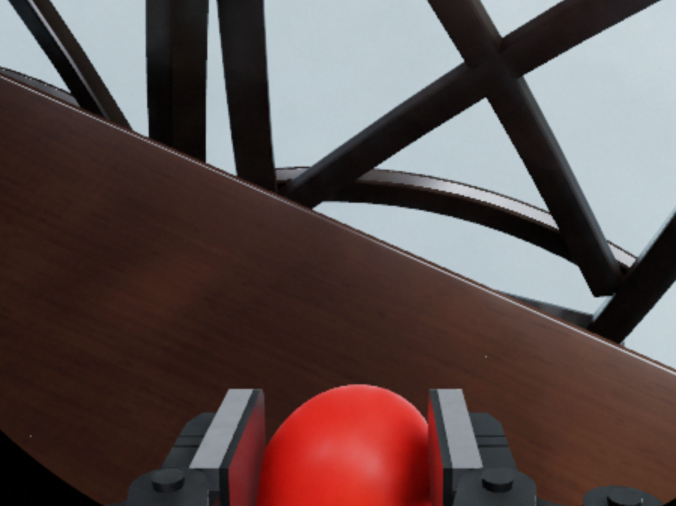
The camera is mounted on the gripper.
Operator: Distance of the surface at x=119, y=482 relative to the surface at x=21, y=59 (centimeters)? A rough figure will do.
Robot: 121 cm
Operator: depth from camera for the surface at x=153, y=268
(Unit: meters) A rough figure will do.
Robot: 0.37 m
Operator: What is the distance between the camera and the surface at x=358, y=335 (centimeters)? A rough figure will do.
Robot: 35 cm
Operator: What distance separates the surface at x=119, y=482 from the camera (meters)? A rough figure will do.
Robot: 0.32 m
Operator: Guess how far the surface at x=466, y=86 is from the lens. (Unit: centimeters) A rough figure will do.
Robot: 57 cm
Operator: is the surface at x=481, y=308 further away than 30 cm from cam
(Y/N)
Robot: Y
